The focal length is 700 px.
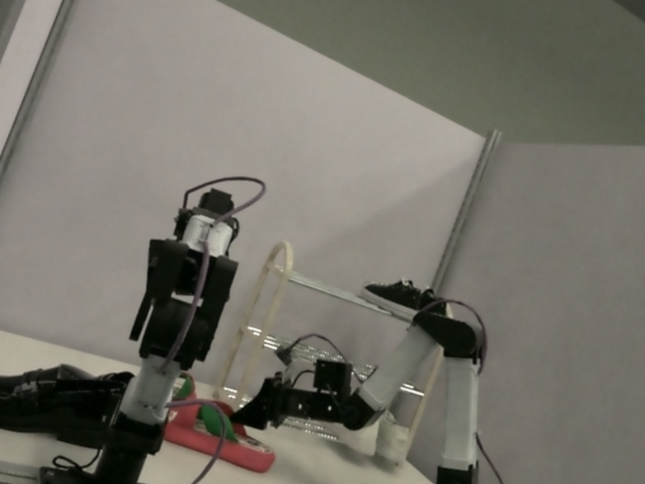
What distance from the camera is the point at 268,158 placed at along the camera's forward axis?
6.131 ft

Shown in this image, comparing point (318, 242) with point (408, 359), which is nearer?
point (408, 359)

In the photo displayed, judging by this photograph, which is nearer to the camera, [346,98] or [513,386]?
[513,386]

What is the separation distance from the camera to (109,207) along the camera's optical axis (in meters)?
1.737

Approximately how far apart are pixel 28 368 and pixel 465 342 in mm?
893

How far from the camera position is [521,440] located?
162.9 cm

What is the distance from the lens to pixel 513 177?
1.985 m

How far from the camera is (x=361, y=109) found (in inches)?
76.69

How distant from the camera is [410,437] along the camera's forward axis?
5.810 feet

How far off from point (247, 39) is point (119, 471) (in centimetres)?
116.3

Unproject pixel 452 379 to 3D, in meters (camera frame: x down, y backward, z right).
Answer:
(0.253, -1.292, 0.239)

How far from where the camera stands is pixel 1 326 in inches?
66.38

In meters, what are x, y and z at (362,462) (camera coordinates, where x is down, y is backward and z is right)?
(0.529, -1.701, 0.097)

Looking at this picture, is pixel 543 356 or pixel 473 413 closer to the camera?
pixel 473 413

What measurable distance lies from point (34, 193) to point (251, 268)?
0.563 m

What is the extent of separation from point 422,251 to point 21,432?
1246 mm

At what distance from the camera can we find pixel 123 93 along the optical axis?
1.711m

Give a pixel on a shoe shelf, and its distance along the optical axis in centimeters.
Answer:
(266,341), 168.5 centimeters
